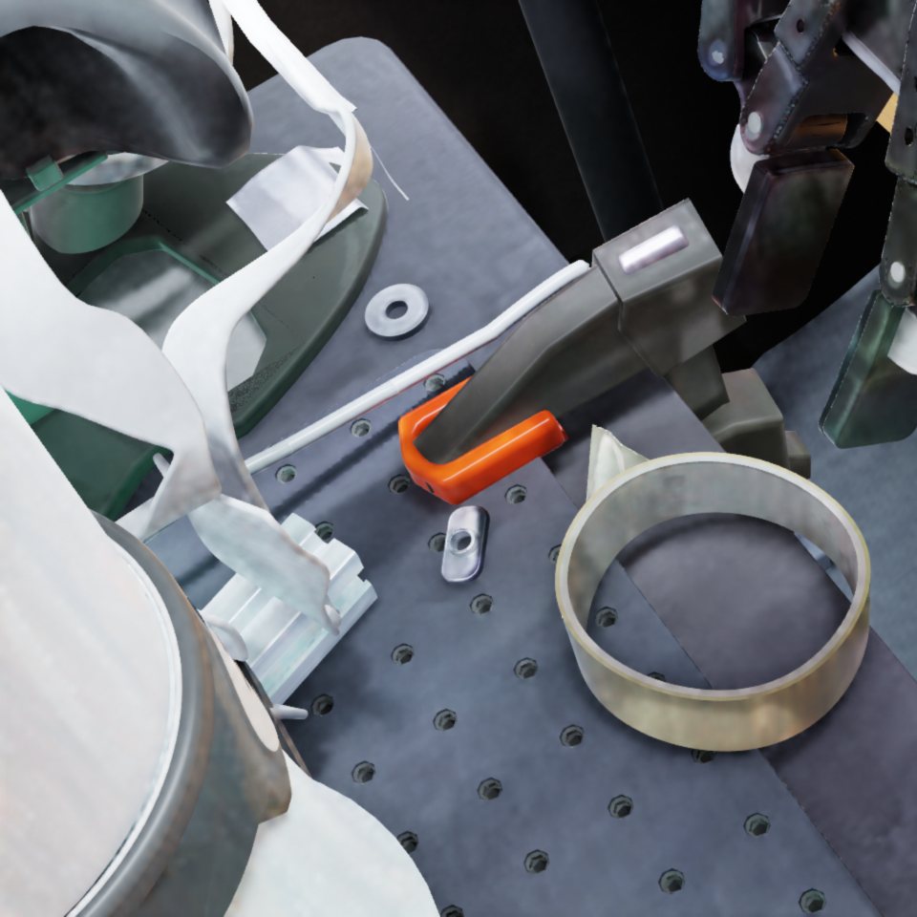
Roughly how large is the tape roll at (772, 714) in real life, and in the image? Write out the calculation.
Actual size ≈ 8.2 cm
Opposite edges: (556, 568), (868, 632)
Size in the image = √((868 - 556)² + (632 - 568)²) = 318 px
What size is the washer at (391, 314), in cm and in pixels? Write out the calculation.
Actual size ≈ 2.0 cm
Opposite edges: (367, 327), (427, 297)
Size in the image = √((427 - 367)² + (327 - 297)²) = 67 px
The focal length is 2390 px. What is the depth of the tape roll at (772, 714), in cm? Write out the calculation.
Distance = focal length × actual size / size in the image = 2390 × 8.2 / 318 = 61.6 cm
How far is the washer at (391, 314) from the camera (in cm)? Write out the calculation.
Distance = focal length × actual size / size in the image = 2390 × 2.0 / 67 = 71.3 cm
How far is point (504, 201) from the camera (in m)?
0.751
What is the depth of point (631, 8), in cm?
147.0
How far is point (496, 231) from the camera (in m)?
0.744
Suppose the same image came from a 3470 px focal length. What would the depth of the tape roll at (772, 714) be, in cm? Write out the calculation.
Distance = focal length × actual size / size in the image = 3470 × 8.2 / 318 = 89.5 cm
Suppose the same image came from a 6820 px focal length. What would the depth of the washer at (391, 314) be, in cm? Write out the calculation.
Distance = focal length × actual size / size in the image = 6820 × 2.0 / 67 = 203.6 cm
